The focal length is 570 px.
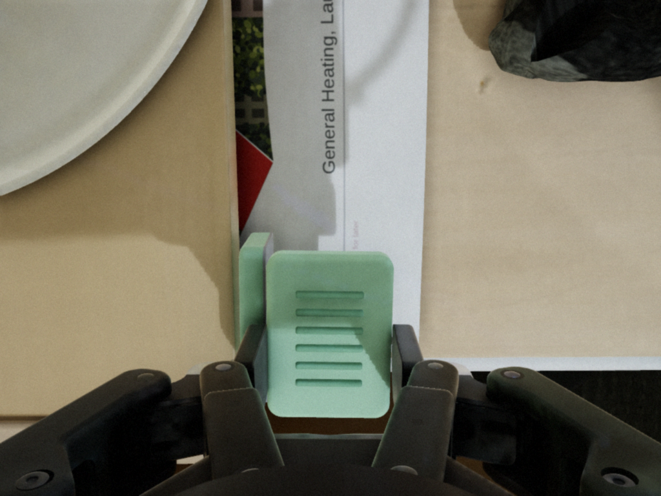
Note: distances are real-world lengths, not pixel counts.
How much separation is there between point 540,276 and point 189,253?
0.153 m

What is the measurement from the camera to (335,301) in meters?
0.183

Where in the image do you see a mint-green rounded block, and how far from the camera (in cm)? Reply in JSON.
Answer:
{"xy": [315, 293], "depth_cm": 18.2}

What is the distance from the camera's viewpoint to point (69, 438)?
0.373ft

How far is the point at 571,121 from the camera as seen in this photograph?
243 millimetres

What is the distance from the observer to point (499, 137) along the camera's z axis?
0.244m

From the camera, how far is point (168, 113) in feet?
0.688

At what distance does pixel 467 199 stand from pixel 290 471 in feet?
0.668

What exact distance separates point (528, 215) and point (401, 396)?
0.503ft

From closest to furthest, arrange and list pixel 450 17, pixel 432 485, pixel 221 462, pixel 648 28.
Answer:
pixel 432 485, pixel 221 462, pixel 648 28, pixel 450 17

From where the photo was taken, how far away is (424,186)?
242 mm

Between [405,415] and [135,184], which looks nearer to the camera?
[405,415]

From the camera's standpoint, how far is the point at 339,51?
233mm

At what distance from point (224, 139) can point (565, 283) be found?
161 millimetres

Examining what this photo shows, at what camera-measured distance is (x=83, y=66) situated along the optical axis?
0.655 feet

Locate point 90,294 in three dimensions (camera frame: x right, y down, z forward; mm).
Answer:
(-94, 18, 222)

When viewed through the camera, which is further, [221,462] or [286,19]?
[286,19]

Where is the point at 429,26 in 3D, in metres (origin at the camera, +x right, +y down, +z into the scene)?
(0.041, -0.092, 0.236)
